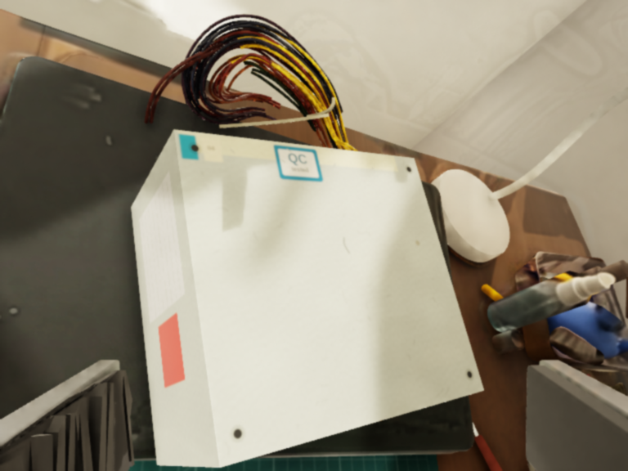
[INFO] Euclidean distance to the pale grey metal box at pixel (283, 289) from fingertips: 12.8 cm
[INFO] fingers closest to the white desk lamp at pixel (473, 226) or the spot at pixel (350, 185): the spot at pixel (350, 185)
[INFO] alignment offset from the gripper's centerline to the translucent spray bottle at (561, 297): right: 21.3 cm and down: 3.1 cm
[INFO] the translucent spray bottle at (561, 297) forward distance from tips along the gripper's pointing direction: 32.4 cm
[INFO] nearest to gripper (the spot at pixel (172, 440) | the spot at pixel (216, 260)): the spot at pixel (216, 260)
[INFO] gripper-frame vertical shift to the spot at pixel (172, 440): down: 6.7 cm
